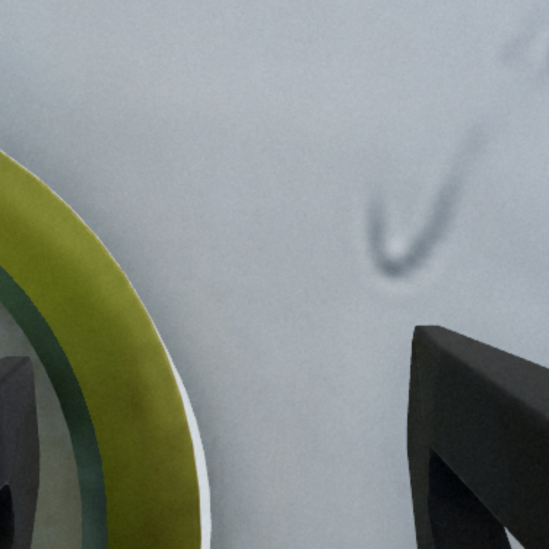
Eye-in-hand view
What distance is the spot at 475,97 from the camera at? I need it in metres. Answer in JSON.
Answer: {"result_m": 0.195}
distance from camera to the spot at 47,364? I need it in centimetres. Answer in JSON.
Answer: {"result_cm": 13.9}
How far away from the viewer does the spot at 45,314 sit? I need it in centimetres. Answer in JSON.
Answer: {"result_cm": 14.0}
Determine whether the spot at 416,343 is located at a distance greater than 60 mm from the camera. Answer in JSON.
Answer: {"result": true}
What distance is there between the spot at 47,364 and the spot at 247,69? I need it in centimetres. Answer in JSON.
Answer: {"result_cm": 7.2}
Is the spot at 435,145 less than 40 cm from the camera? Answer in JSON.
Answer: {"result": true}
